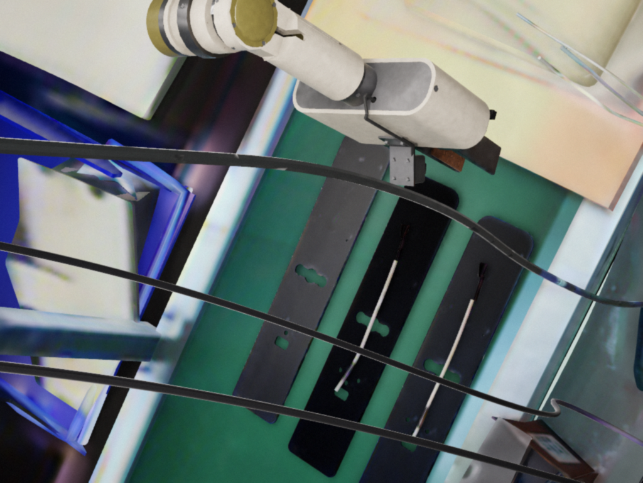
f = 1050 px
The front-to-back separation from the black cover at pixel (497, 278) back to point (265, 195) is 0.18 meters.
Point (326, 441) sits 1.26 meters from the camera.
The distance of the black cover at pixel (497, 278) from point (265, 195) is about 0.34 meters.
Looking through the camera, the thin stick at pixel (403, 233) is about 1.24 meters away.
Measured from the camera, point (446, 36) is 1.22 meters away.
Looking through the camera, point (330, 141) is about 1.32 meters away.
